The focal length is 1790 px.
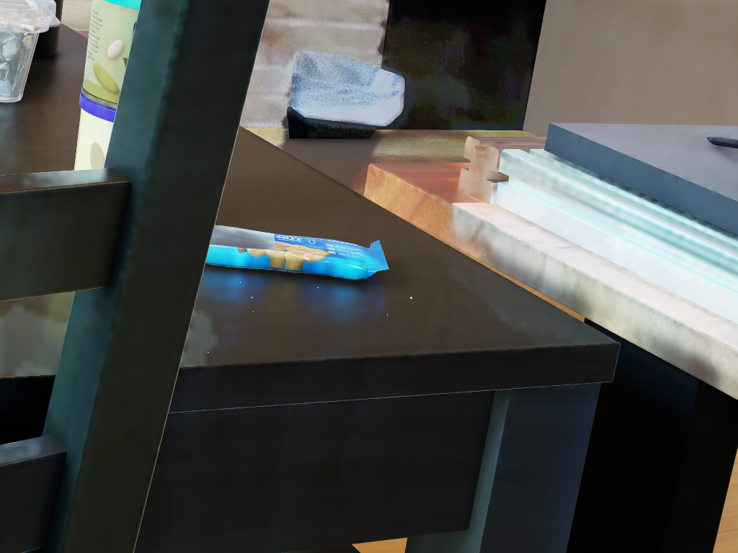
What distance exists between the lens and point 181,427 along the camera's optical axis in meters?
0.823

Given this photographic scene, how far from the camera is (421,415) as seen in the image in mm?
896

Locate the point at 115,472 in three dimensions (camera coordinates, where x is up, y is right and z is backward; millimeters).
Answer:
(-81, -105, -744)

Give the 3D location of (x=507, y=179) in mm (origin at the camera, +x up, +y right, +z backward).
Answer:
(69, 98, -1276)

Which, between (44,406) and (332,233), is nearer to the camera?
(44,406)

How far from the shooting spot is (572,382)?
0.927 metres

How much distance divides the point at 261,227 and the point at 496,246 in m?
0.227

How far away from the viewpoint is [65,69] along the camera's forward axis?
1.367 metres

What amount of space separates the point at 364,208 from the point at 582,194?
0.525 feet

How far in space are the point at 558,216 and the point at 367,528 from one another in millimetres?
372

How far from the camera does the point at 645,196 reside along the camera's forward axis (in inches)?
46.56

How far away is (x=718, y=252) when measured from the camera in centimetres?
108.4

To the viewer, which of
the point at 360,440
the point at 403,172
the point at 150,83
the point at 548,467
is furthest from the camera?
the point at 403,172

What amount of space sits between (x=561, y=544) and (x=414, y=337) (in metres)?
0.159

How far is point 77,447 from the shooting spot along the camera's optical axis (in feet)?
2.407

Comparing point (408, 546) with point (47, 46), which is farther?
point (47, 46)

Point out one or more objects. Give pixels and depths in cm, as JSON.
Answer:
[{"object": "granola bar", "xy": [285, 247], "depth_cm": 96.1}]

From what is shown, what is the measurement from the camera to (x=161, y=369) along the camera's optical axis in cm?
72.9
